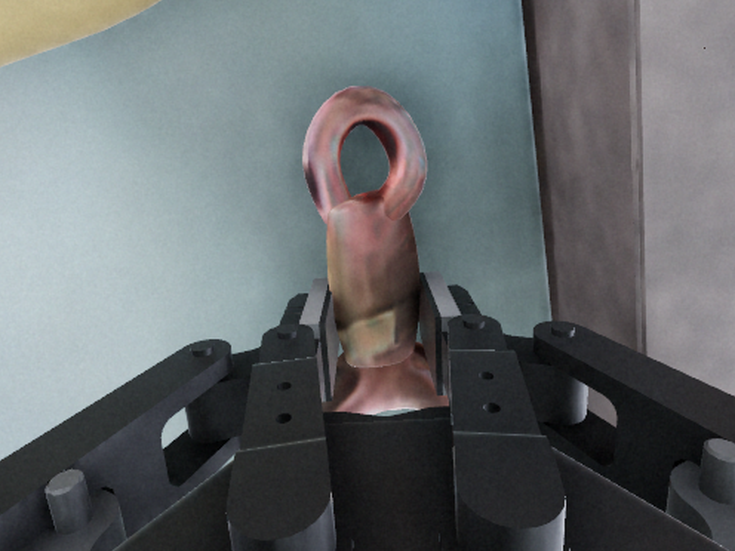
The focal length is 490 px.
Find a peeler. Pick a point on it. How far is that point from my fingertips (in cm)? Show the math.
Where the fingertips would meet: at (378, 311), depth ~ 15.2 cm
Peeler: at (362, 259), depth ~ 13.7 cm
Forward = object depth - fingertip depth = 13.7 - 15.2 = -1.5 cm
Right of the fingertips ~ -0.5 cm
Down from the fingertips ~ -1.7 cm
Straight-line distance = sqrt(forward**2 + right**2 + down**2) = sqrt((-1.5)**2 + (-0.5)**2 + (-1.7)**2) = 2.3 cm
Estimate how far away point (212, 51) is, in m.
0.152
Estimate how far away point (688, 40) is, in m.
0.096
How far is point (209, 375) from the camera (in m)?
0.101
